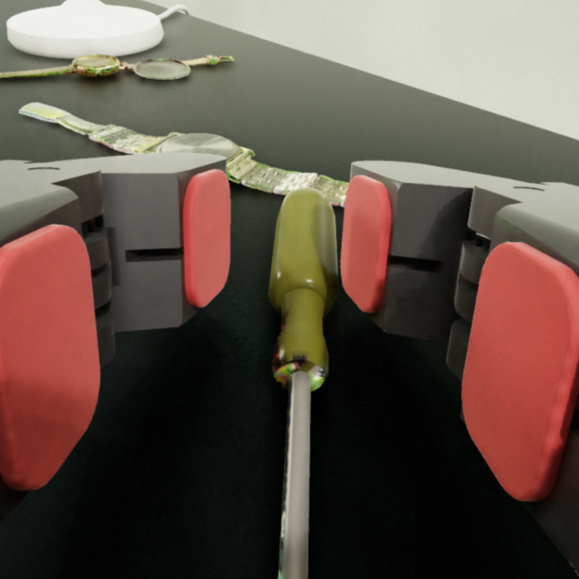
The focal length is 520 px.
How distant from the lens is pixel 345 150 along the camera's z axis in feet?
0.927

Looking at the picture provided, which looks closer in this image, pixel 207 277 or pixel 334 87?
pixel 207 277

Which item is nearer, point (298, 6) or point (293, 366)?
point (293, 366)

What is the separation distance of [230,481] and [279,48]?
0.395m

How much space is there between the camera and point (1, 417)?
63 millimetres

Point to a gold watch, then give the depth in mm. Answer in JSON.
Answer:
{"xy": [95, 67], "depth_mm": 351}

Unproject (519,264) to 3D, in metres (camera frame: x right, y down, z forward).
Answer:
(0.032, -0.003, 0.073)

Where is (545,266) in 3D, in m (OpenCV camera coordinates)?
(0.033, -0.003, 0.066)

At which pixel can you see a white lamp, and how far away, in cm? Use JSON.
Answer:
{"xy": [68, 36], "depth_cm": 38.0}

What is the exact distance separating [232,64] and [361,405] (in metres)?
0.327

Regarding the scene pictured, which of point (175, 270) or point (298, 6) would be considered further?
point (298, 6)

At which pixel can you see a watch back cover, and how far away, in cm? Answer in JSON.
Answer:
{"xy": [146, 69], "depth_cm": 36.8}

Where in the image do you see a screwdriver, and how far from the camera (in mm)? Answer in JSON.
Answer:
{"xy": [304, 302], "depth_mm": 154}

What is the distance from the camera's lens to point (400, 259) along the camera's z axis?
133 mm

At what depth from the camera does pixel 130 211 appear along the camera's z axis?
0.118m

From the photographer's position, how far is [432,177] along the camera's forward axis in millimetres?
131

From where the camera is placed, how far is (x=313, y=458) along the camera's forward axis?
0.134 metres

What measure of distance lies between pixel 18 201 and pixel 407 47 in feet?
2.954

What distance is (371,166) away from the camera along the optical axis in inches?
5.86

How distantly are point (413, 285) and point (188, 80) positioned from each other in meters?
0.294

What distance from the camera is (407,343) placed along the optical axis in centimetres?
16.8
